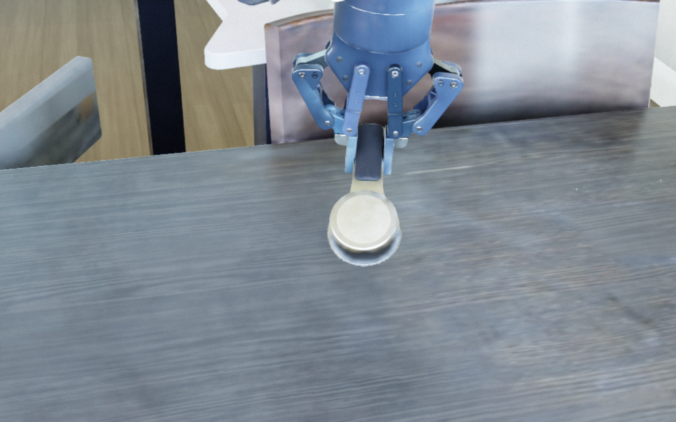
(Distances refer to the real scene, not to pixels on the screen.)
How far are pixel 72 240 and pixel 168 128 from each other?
4.440 feet

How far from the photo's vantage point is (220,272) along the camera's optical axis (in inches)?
27.79

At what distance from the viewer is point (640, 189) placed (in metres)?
0.83

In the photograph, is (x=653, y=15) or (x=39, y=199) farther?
(x=653, y=15)

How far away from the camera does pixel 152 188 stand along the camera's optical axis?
811mm

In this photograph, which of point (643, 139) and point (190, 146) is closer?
point (643, 139)

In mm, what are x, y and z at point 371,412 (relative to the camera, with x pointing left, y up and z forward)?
(-23, -137, 582)

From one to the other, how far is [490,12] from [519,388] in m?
0.51

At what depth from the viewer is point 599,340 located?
0.65 meters

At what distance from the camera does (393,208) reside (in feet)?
2.19

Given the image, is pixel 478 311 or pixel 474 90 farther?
pixel 474 90

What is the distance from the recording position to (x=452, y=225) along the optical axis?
77.4 centimetres

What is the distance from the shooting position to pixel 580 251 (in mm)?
745

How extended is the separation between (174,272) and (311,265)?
113mm

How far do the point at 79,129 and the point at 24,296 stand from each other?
0.40 metres

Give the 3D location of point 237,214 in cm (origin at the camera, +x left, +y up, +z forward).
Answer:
(9.1, -0.3, 77.8)

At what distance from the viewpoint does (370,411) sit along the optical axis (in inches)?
22.93
